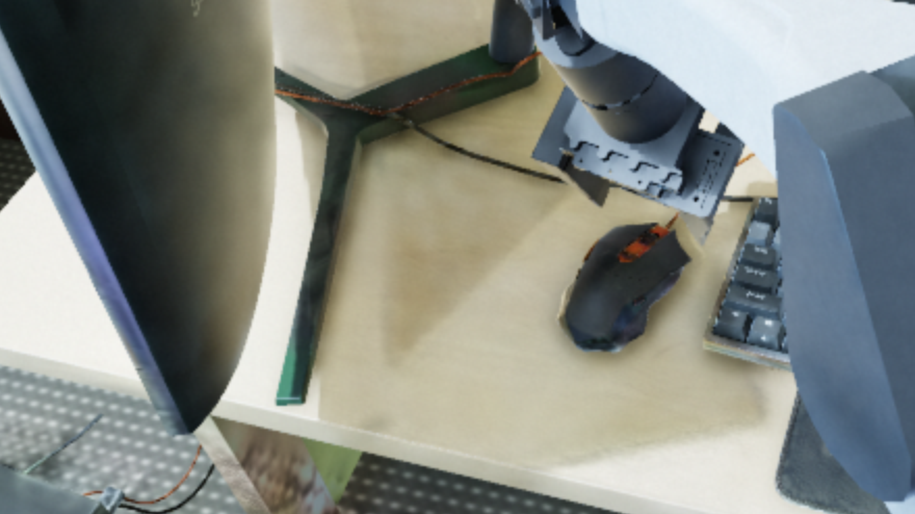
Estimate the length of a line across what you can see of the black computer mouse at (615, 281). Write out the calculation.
Real size ≈ 6.0 cm
Opposite edges: (584, 260), (651, 305)
Size in the image = √((651 - 584)² + (305 - 260)²) = 81 px
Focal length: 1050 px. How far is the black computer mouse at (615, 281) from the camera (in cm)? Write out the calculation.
Depth = focal length · real size / size in the image = 1050 · 6.0 / 81 = 77.8 cm
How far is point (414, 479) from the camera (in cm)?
155.6
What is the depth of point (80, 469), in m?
1.61
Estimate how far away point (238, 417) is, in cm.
75.7
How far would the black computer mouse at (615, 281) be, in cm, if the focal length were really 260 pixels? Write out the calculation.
Depth = focal length · real size / size in the image = 260 · 6.0 / 81 = 19.3 cm
